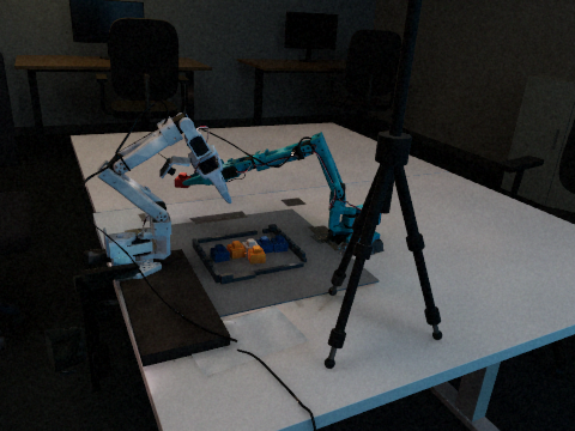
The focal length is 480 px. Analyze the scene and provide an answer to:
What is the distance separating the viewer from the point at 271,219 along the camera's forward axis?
4.051 ft

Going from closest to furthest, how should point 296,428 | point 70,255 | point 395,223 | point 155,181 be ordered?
1. point 296,428
2. point 395,223
3. point 155,181
4. point 70,255

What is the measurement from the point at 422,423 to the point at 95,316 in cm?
116.6

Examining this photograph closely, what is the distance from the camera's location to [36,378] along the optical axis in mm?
1678

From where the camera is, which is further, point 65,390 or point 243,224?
point 65,390

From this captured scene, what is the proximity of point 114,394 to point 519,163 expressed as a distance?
180.1 centimetres

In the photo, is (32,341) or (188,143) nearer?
(188,143)

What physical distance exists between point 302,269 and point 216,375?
348 mm

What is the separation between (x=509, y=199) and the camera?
4.911ft

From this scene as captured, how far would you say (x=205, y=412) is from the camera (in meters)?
0.64

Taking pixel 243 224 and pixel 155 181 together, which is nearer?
pixel 243 224

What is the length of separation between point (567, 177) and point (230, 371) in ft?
6.41

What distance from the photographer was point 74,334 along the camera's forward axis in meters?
0.90

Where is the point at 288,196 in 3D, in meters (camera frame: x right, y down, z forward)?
(0.001, -0.054, 1.401)

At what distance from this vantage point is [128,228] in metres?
1.15

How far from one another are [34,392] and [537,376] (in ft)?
5.95

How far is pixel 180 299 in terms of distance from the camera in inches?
33.33

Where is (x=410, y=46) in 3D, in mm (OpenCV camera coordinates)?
(162, -224, 639)

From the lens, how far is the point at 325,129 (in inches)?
87.48

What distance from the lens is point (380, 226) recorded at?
1.24m

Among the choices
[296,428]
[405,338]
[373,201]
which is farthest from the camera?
[405,338]

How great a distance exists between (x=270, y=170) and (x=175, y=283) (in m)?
0.79

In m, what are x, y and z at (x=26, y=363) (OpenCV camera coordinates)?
(-0.939, 0.533, 1.745)
